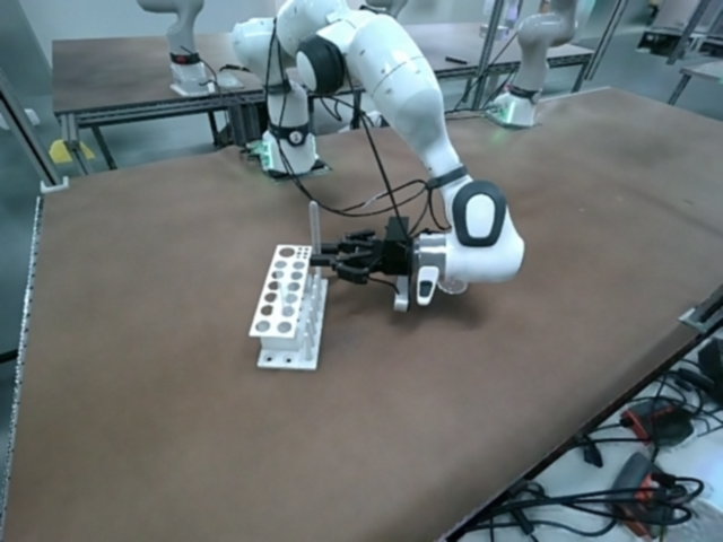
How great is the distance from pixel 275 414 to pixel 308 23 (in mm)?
711

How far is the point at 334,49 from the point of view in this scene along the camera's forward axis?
621 mm

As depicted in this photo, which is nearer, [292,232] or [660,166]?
[292,232]

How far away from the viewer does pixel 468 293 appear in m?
0.786

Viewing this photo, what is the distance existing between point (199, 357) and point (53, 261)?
453 millimetres

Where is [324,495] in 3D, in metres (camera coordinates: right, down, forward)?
(-0.050, 0.307, 0.488)

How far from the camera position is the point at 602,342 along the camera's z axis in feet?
2.319

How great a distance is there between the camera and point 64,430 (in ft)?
1.735

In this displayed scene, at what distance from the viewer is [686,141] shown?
151.7 centimetres

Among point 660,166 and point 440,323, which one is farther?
point 660,166

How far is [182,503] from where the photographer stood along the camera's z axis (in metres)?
0.472

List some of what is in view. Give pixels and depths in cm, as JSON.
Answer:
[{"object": "white rack", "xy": [280, 339], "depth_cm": 62.1}, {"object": "clear test tube", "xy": [316, 238], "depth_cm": 66.0}]

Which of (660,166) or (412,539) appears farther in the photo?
(660,166)

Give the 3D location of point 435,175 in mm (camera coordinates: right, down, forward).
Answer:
(146, -189, 703)

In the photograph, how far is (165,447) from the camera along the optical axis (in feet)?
1.706

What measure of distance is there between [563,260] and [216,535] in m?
0.891

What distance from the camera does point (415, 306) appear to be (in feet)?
2.453

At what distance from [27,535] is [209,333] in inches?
13.19
